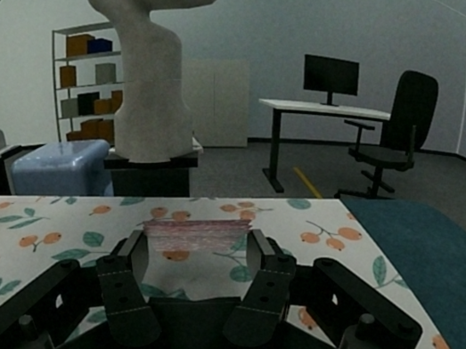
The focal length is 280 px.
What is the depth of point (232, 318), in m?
0.07
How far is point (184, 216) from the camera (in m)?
0.31
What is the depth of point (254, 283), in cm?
8.6
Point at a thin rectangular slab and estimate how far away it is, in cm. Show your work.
Position in the image: (181, 242)
Endpoints: (150, 241), (239, 239)
Span in the image = √((239 − 150)² + (241 − 239)²) = 89 px
Real span ≈ 5.7 cm
Distance = focal length × real span ÷ span in the image = 280 × 5.7 ÷ 89 = 17.9 cm
